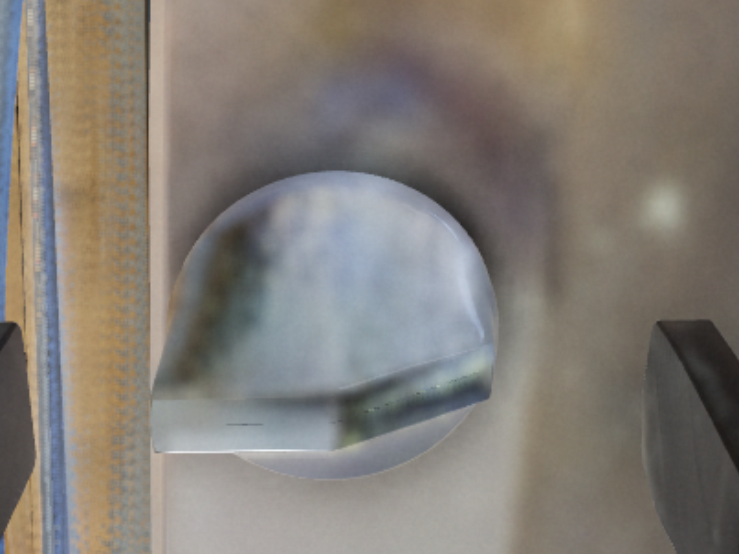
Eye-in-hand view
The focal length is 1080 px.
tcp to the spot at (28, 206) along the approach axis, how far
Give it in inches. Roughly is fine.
Roughly 13 in

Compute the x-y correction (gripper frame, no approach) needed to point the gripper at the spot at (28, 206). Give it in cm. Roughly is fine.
Left: 15 cm / down: 10 cm

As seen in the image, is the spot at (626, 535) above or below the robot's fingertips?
Below

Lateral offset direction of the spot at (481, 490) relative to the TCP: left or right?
Right

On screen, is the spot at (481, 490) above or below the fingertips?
Below

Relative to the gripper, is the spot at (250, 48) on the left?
Yep

